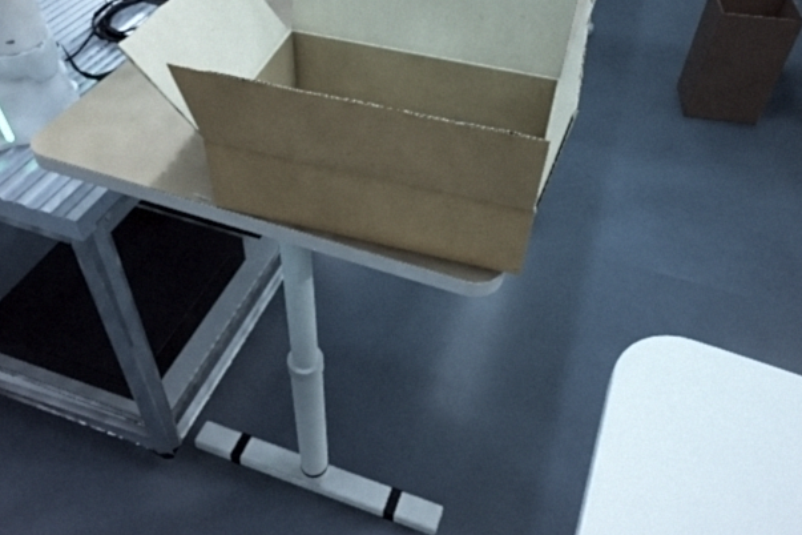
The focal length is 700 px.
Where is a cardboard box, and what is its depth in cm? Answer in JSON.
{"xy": [442, 103], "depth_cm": 91.8}
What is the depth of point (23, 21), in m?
0.960
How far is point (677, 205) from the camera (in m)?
2.205
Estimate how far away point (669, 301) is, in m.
1.917
